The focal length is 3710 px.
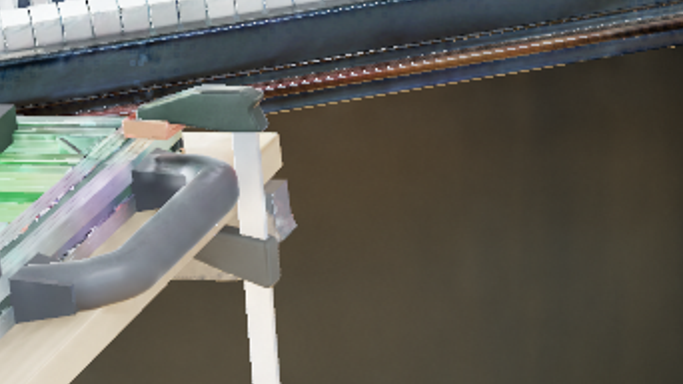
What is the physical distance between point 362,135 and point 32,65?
0.57 m

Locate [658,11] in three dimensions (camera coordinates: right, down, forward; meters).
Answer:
(0.260, -0.148, 3.045)

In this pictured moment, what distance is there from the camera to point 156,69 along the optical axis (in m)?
3.00

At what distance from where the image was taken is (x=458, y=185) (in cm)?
351.0

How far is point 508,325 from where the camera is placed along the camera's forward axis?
356.4cm

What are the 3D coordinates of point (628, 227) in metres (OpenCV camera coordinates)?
(0.274, 0.033, 3.550)

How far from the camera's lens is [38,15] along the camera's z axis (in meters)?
3.01

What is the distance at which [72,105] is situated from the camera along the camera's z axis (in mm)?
2995

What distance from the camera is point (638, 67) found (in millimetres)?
3499

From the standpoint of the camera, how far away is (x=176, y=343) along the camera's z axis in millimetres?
3518

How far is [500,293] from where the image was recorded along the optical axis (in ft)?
11.65

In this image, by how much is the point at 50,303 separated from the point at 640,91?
3.990 ft

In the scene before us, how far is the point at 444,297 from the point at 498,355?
82mm

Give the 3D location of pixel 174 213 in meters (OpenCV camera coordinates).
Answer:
(-0.111, 0.014, 2.468)

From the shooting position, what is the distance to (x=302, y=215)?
349.6 centimetres
